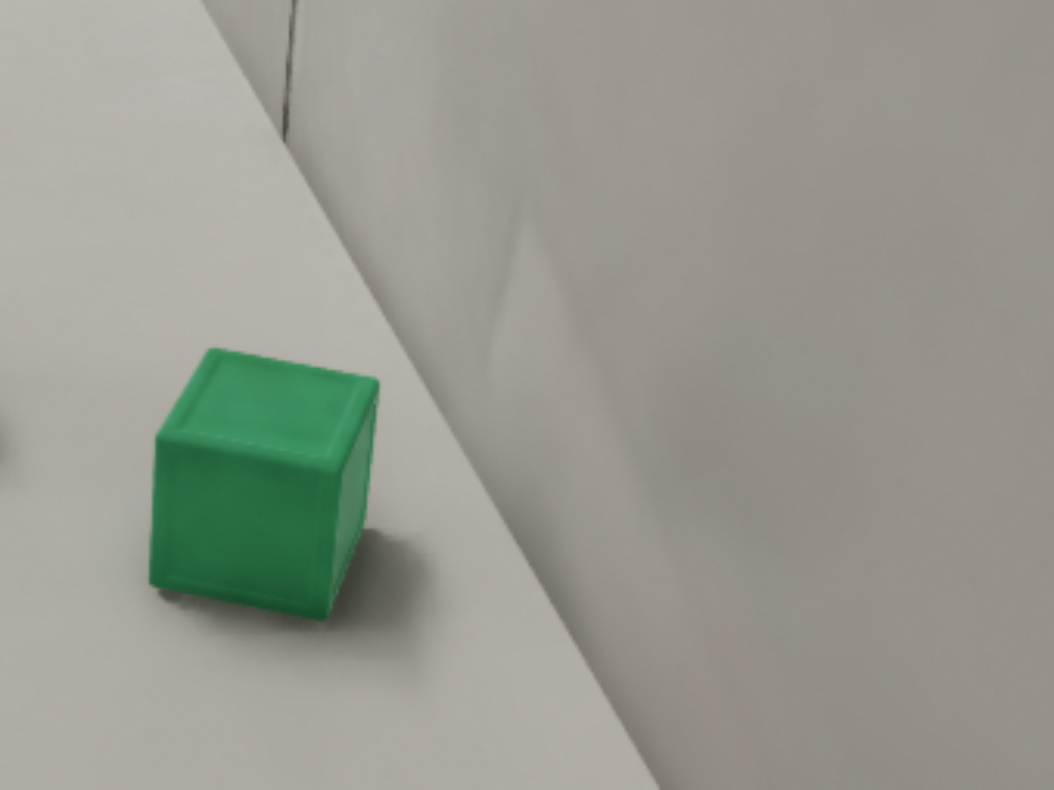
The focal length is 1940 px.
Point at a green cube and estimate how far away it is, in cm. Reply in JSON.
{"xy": [272, 508], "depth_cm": 55.4}
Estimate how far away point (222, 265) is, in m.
0.759
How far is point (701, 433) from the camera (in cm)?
49.3
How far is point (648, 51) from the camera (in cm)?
50.9
